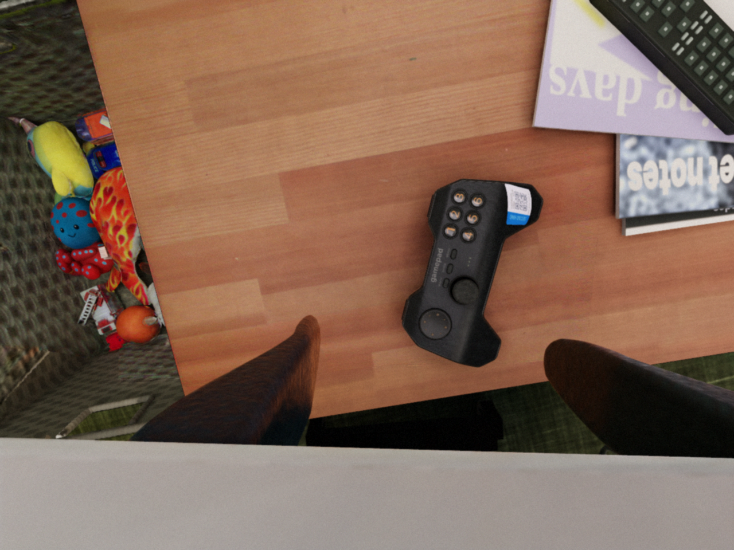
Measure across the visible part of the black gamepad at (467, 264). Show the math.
Real size ≈ 14.5 cm
Edges: (440, 356), (493, 180)
Size in pixels = √((493 − 440)² + (356 − 180)²) = 184 px
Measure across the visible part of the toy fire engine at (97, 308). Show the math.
Real size ≈ 9.1 cm
Edges: (88, 288), (108, 332)
Size in pixels = √((108 − 88)² + (332 − 288)²) = 48 px
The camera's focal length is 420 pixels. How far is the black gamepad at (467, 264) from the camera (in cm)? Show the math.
Distance = focal length × real size / size in pixels = 420 × 14.5 / 184 = 33.1 cm
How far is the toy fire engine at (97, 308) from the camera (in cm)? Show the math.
Distance = focal length × real size / size in pixels = 420 × 9.1 / 48 = 79.6 cm
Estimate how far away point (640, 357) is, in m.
0.391
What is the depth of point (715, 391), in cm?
9.2
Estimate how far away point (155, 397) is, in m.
0.589
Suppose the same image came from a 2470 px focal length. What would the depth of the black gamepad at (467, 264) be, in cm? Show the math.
Distance = focal length × real size / size in pixels = 2470 × 14.5 / 184 = 194.6 cm
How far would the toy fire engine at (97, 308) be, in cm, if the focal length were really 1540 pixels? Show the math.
Distance = focal length × real size / size in pixels = 1540 × 9.1 / 48 = 292.0 cm
